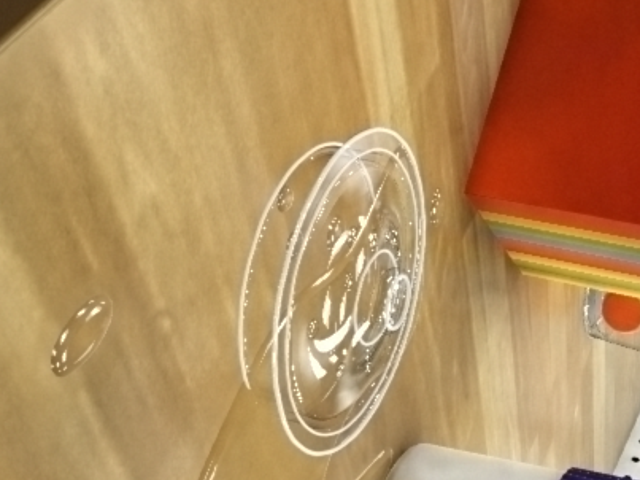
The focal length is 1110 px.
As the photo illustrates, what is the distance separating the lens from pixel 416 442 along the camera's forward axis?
1.405 ft

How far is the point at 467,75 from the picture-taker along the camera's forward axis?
15.87 inches

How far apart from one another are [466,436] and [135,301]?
0.896ft

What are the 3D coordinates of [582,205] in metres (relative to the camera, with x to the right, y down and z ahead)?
(0.097, -0.013, 0.403)

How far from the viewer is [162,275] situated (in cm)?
25.2

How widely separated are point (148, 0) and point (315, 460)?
0.164 m

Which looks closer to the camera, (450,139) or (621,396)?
(450,139)

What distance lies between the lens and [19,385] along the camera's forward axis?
21.6cm

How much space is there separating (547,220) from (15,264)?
0.257 m

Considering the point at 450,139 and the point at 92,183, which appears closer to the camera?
the point at 92,183

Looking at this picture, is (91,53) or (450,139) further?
(450,139)

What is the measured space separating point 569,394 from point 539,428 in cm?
6.3

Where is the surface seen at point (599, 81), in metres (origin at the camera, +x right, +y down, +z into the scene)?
(0.106, -0.060, 0.416)

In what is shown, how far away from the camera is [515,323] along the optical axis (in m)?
0.524

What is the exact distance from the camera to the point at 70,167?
0.218 m

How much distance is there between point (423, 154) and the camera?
379 mm

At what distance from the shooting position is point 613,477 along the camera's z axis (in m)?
0.390
